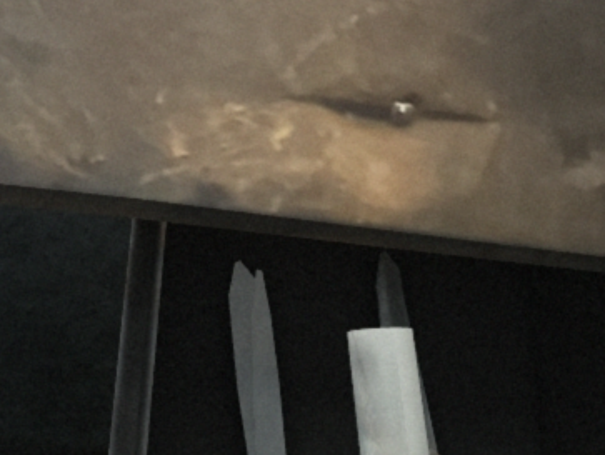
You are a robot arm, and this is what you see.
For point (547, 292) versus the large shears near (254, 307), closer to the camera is the large shears near (254, 307).
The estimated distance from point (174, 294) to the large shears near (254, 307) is 4.8 cm.
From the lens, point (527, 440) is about 48.2 cm away.
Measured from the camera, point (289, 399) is 41.8 cm away.
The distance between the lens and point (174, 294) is 40.1 cm.
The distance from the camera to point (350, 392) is 43.6 cm.
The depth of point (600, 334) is 46.0 cm.
